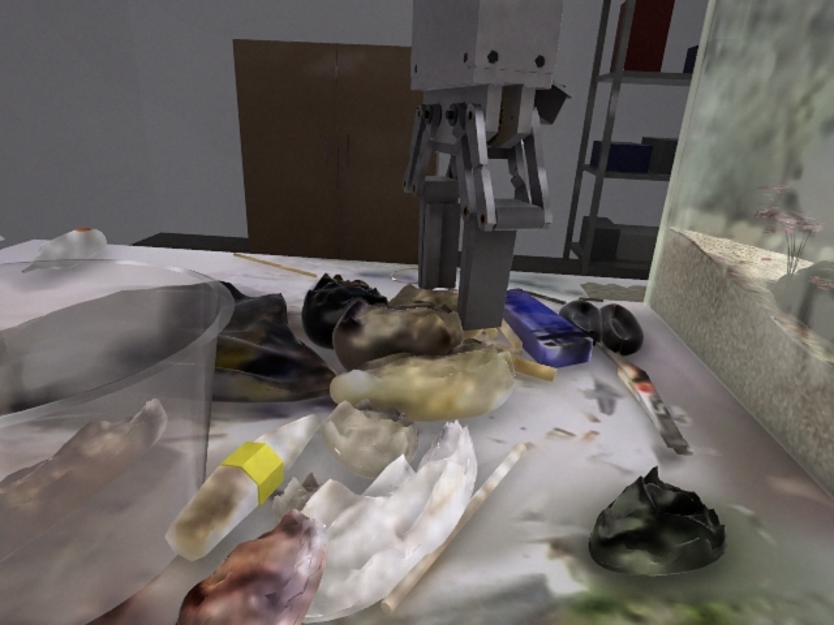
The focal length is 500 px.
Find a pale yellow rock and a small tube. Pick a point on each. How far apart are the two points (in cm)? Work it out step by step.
Pale yellow rock: pixel (463, 383), depth ≈ 21.3 cm
Small tube: pixel (218, 511), depth ≈ 15.2 cm
Difference in the image plane ≈ 8.5 cm
Depth difference = 21.3 − 15.2 = 6.1 cm
Total distance = √(difference in the image plane² + depth difference²) = √(8.5² + 6.1²) = 10.5 cm
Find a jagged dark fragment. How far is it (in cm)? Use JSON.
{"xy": [652, 517], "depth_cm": 16.3}
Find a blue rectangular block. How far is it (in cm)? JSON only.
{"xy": [551, 349], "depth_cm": 27.0}
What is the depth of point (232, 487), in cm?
16.0
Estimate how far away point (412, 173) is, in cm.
31.9
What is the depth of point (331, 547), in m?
0.147
